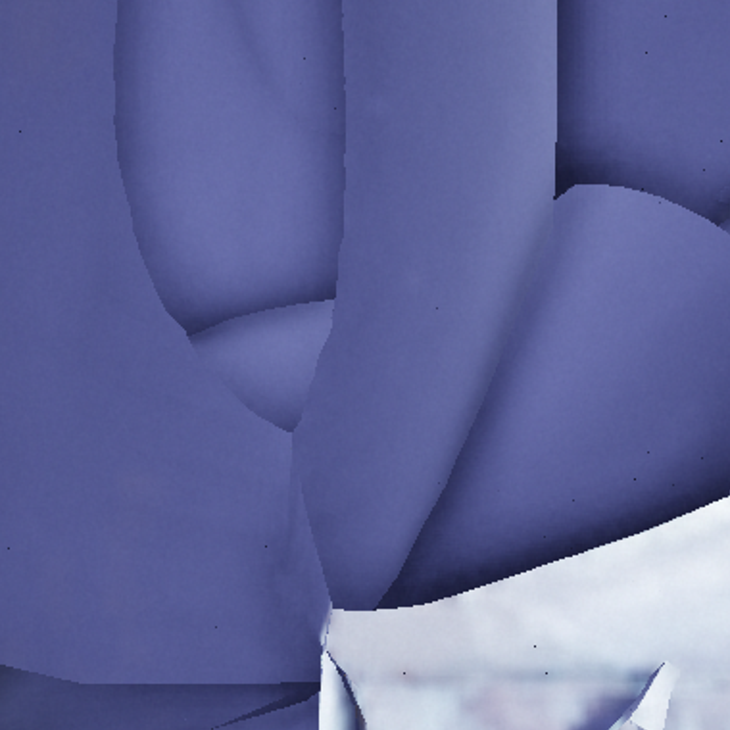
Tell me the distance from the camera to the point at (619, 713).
roughly 18 millimeters
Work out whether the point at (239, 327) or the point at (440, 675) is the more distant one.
the point at (239, 327)
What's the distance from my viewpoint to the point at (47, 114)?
roughly 15 millimeters
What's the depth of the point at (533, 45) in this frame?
roughly 34 millimeters
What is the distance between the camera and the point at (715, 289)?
roughly 27 millimeters
